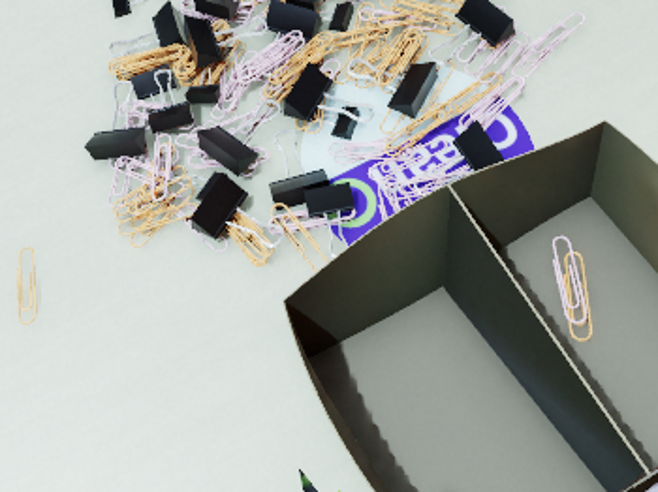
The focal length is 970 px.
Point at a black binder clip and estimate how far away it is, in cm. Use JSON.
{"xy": [219, 199], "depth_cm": 52.1}
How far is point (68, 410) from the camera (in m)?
0.49
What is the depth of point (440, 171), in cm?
52.0
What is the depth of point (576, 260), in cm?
48.4
